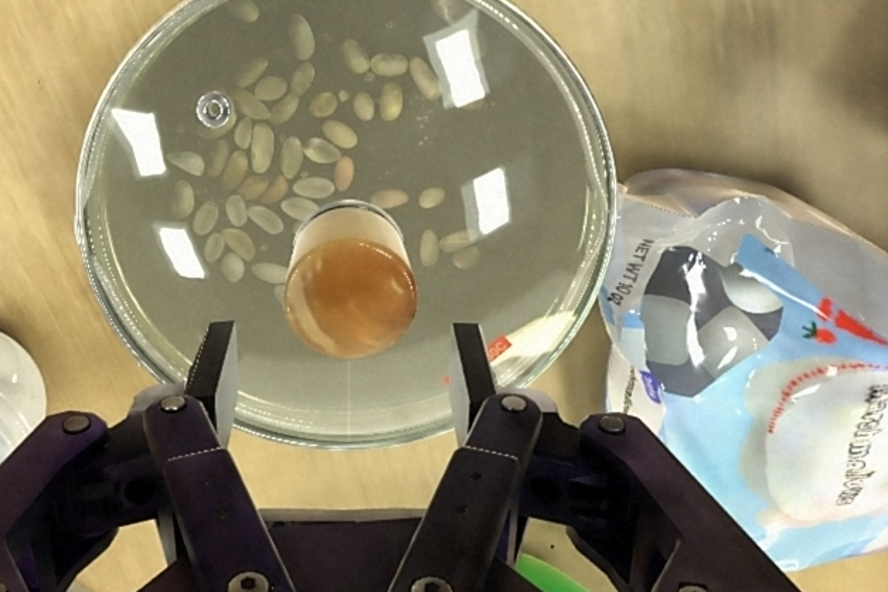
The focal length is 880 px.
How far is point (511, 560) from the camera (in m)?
0.160
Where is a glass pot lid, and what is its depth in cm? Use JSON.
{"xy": [235, 194], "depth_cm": 25.8}
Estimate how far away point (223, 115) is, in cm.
25.0
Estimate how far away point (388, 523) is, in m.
0.148
